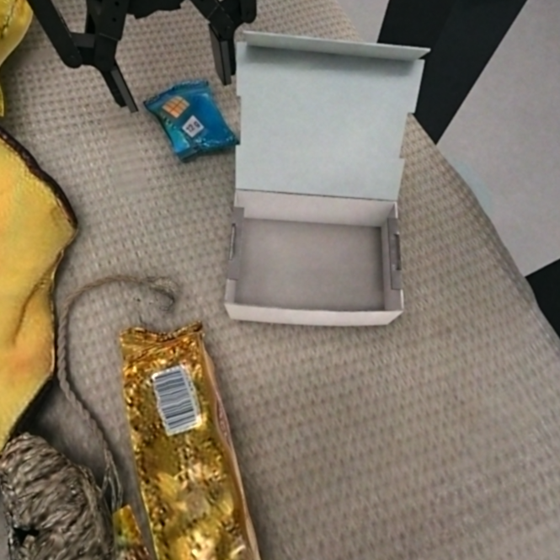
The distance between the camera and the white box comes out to 23.8 cm.
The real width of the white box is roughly 12.8 cm.
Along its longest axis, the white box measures 18.8 cm.
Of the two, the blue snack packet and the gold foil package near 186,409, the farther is the blue snack packet.
